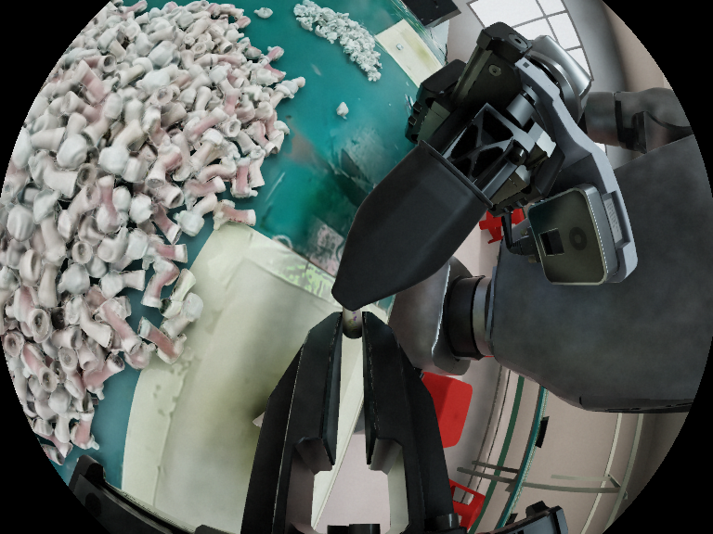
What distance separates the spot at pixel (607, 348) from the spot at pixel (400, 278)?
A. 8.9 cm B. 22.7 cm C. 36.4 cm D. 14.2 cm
D. 14.2 cm
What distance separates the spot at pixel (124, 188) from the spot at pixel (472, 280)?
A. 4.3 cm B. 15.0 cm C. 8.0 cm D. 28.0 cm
D. 28.0 cm
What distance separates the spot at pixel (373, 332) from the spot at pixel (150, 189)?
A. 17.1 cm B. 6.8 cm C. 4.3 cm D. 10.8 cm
D. 10.8 cm
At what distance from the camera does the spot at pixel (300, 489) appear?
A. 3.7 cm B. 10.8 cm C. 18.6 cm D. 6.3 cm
A. 3.7 cm
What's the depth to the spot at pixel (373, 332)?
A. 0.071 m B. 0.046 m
A. 0.071 m
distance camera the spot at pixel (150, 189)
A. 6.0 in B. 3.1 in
B. 3.1 in
